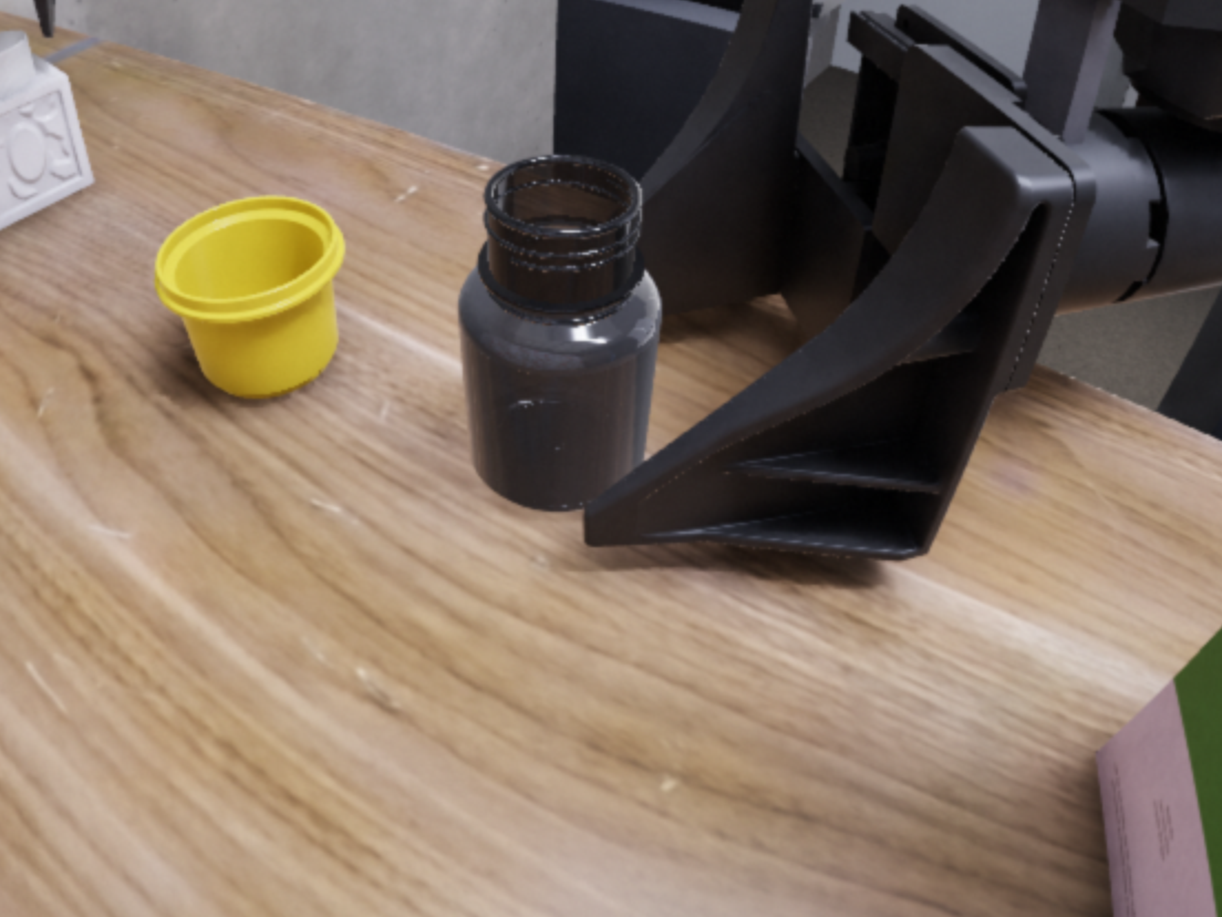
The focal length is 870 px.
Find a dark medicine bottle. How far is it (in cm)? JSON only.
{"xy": [574, 359], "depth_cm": 17.9}
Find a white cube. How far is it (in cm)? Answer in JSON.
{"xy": [21, 162], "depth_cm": 29.4}
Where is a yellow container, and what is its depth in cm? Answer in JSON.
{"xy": [257, 286], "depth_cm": 25.9}
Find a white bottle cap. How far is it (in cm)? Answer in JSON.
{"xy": [12, 60], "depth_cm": 27.8}
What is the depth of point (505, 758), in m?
0.162
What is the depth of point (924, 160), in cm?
17.6
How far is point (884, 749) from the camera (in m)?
0.167
